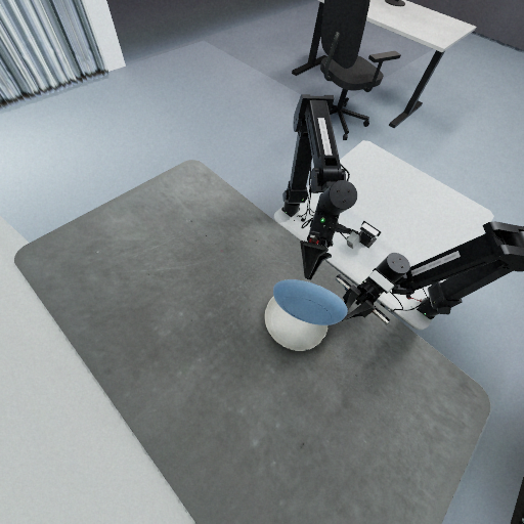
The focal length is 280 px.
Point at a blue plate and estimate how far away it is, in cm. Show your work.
Position in the image: (303, 303)
Edges: (273, 290), (346, 315)
Size in pixels = sqrt((346 - 273)^2 + (315 - 290)^2) = 77 px
True size ≈ 18.9 cm
Depth = focal length * true size / size in pixels = 280 * 18.9 / 77 = 68.7 cm
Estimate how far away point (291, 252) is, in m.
1.020
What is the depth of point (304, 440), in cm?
71.7
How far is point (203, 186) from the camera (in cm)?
115.2
